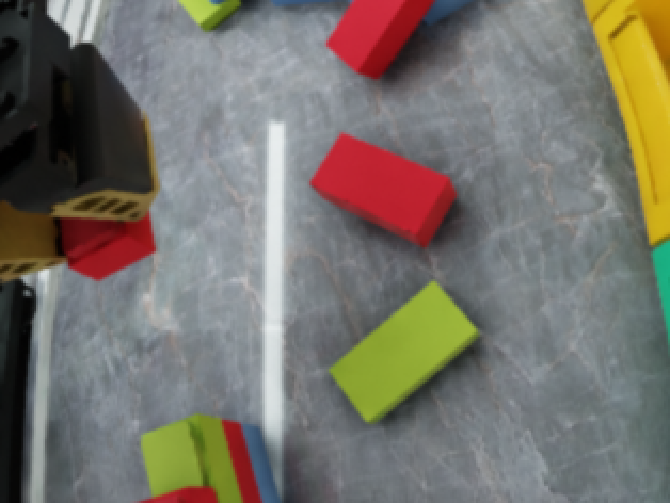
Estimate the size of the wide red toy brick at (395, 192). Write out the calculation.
Real size ~ 6.6 cm
Edge pixels: (324, 158), (443, 215)
Size in pixels = sqrt((443 - 324)**2 + (215 - 158)**2) = 132 px
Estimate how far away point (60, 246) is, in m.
0.24
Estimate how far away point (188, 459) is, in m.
0.25
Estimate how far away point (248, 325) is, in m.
0.33
